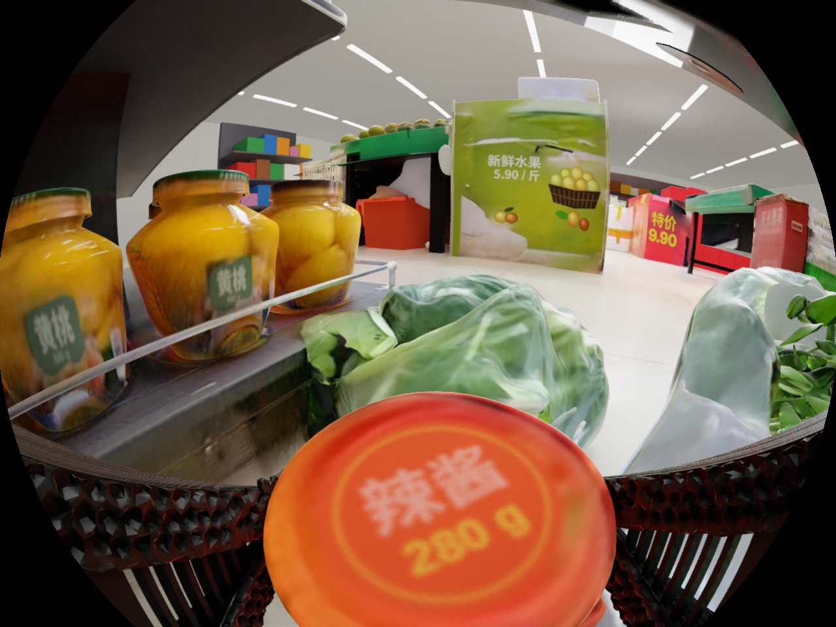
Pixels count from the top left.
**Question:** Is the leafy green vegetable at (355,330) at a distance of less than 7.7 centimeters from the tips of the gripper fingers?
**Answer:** No.

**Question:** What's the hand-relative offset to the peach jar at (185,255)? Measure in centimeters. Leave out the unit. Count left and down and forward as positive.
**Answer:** 14.8, -10.1, 5.4

